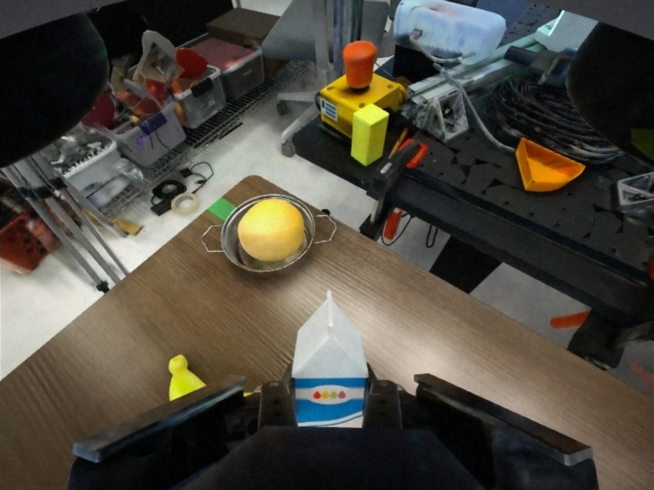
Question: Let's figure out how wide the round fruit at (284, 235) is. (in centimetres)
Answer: 6.5 centimetres

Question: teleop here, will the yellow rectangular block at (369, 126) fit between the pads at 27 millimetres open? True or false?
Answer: False

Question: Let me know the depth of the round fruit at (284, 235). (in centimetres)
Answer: 26.1 centimetres

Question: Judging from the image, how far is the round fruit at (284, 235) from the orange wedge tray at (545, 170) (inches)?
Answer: 12.2 inches

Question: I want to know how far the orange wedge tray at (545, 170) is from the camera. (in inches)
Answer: 12.6 inches

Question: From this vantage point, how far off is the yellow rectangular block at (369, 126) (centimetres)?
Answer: 30.6 centimetres

